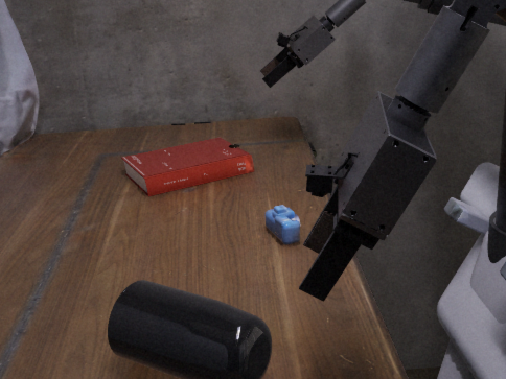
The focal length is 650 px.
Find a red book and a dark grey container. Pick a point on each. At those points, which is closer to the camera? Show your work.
Red book: at (165, 162), depth ~ 135.3 cm
Dark grey container: at (217, 350), depth ~ 67.1 cm
Depths: 67.1 < 135.3
Answer: dark grey container
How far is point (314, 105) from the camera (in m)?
1.78
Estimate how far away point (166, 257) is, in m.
1.03
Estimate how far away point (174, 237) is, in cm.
109.6
